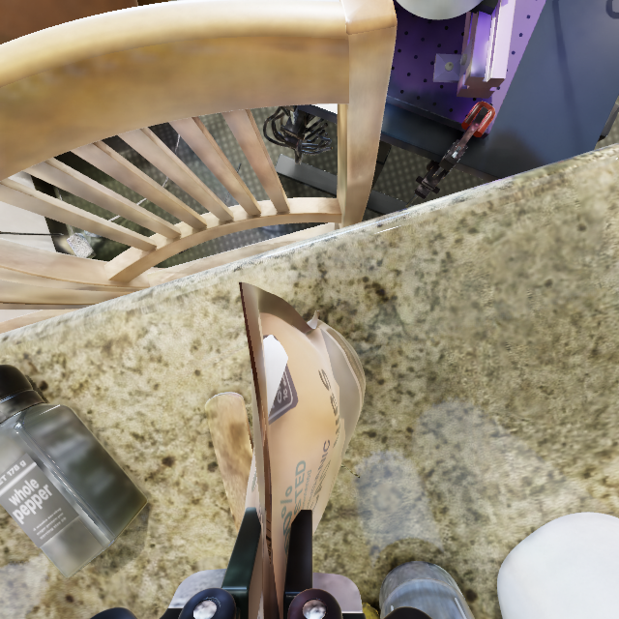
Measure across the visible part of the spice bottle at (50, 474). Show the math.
Real size ≈ 12.7 cm
Opposite edges: (5, 420), (111, 545)
Size in the image = √((111 - 5)² + (545 - 420)²) = 164 px
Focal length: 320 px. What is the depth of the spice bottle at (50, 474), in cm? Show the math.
Distance from the camera = focal length · real size / size in the image = 320 · 12.7 / 164 = 24.8 cm
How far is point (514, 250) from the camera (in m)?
0.260
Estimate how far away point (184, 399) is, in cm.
28.7
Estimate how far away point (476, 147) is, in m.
0.473
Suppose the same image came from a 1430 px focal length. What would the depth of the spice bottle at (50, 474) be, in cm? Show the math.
Distance from the camera = focal length · real size / size in the image = 1430 · 12.7 / 164 = 110.7 cm
